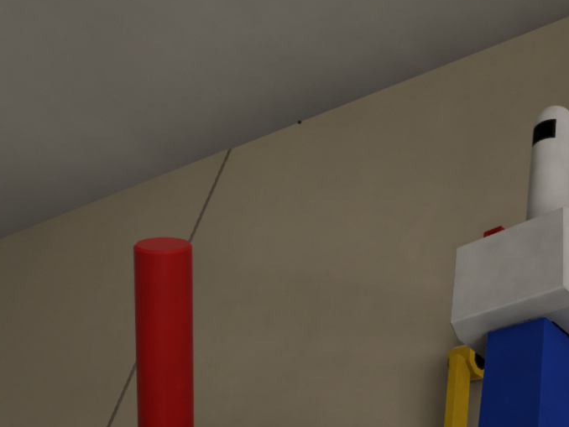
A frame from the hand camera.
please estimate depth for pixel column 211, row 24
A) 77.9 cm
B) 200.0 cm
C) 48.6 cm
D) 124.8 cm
A
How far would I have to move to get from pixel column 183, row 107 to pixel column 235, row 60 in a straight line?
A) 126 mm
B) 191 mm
A
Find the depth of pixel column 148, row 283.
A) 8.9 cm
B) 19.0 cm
A
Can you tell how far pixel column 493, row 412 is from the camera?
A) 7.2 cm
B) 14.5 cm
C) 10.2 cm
B
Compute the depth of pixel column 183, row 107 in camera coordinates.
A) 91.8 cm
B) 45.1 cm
A
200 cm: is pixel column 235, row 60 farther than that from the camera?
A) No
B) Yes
A
